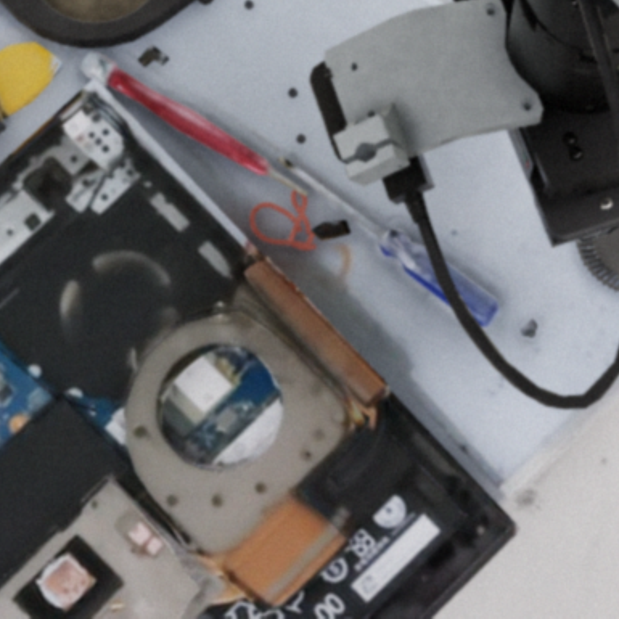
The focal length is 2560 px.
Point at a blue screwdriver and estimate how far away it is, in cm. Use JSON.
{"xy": [417, 261], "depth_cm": 110.1}
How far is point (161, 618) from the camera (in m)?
1.026
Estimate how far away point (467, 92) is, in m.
0.938
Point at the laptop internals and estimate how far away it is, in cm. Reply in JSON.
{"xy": [114, 579], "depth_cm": 103.1}
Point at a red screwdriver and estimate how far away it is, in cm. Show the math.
Location: (180, 114)
Edges: (83, 58), (308, 192)
Apparent span = √((308 − 83)² + (192 − 58)²) = 262 px
Real span ≈ 11.7 cm
Depth = focal length × real span / apparent span = 2560 × 11.7 / 262 = 114.3 cm
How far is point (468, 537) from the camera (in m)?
1.064
